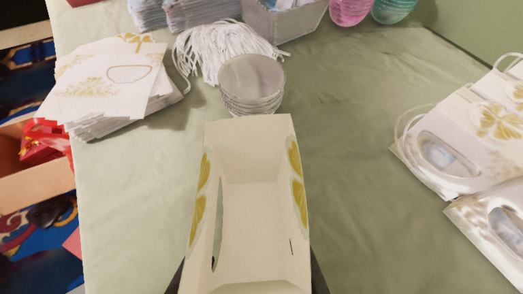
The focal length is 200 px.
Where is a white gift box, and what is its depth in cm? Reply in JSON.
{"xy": [231, 148], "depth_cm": 14.5}
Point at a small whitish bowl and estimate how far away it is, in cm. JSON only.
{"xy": [258, 69], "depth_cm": 27.9}
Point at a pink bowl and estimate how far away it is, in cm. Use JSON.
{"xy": [359, 13], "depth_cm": 38.1}
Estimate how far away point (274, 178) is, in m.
0.206
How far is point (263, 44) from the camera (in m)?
0.370
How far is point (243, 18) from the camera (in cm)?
41.3
